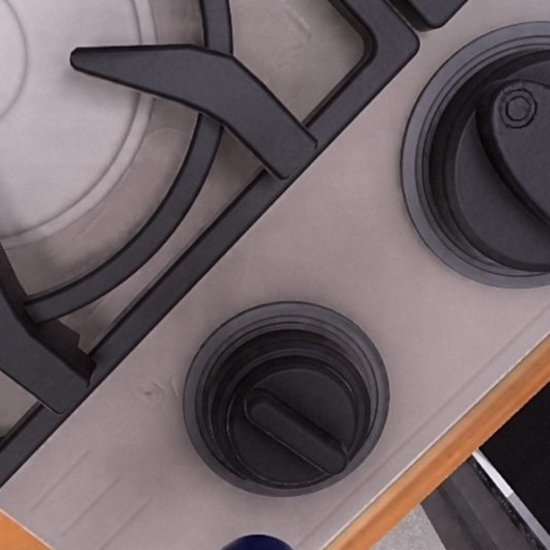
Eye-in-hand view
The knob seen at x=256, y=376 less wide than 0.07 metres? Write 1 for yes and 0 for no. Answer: 1
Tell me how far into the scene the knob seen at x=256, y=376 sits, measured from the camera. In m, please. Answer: 0.180
